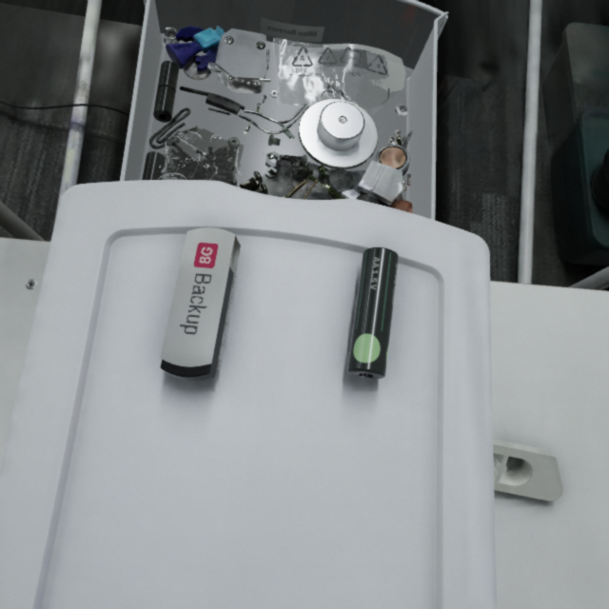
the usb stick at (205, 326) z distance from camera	19 centimetres
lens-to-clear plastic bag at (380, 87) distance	32 centimetres
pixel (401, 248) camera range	22 centimetres
